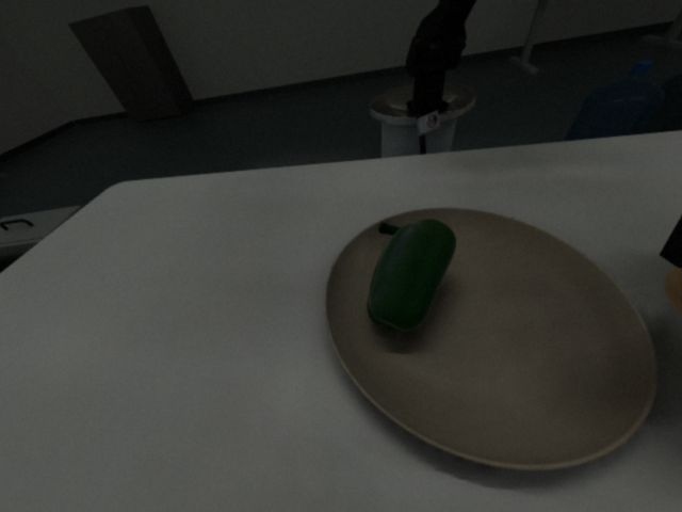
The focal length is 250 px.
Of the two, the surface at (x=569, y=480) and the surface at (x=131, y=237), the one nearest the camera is the surface at (x=569, y=480).
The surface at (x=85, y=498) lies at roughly 164 mm from the camera.
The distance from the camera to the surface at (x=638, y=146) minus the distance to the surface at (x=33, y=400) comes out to 161 mm.
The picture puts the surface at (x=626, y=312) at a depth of 192 mm.
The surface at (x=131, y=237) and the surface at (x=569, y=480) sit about 539 mm from each other.
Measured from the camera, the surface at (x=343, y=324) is 222 mm away.
